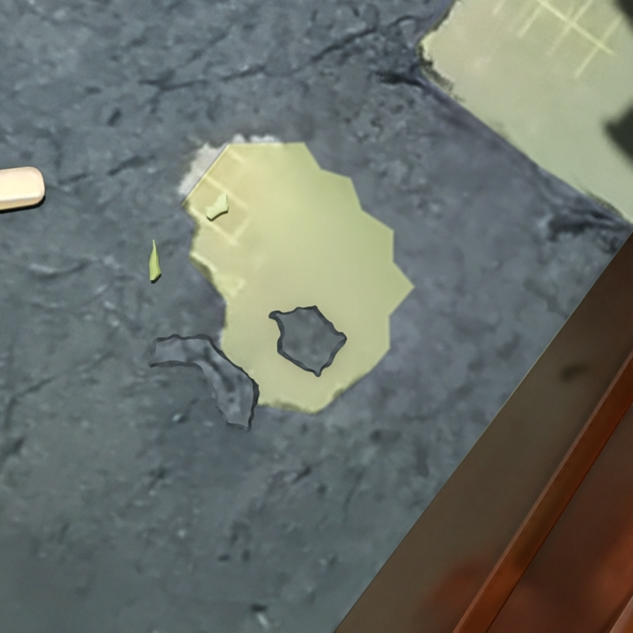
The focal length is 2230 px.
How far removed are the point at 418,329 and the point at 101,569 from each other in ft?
0.370

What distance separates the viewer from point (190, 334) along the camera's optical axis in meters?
0.635

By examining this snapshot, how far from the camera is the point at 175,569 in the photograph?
626 millimetres

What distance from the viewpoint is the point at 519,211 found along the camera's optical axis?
64.3cm

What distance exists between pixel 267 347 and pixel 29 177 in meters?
0.084

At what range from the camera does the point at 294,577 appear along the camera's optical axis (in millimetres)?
627

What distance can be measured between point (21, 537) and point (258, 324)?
0.090 metres

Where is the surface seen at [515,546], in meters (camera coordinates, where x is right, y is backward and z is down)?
(0.127, -1.419, 0.146)

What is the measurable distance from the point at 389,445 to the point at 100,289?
9.3cm

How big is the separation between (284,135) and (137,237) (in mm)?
52

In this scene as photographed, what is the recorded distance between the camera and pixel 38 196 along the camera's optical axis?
2.085ft

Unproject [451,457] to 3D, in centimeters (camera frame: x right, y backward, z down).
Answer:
(3.8, -63.3, 4.0)

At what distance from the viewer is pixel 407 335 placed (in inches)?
25.08

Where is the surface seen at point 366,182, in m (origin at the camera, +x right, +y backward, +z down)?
(0.015, -0.642, -0.039)

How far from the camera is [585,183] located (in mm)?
645

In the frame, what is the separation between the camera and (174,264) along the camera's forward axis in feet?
2.090

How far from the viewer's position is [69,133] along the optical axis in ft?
2.103

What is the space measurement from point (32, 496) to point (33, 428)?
19 mm
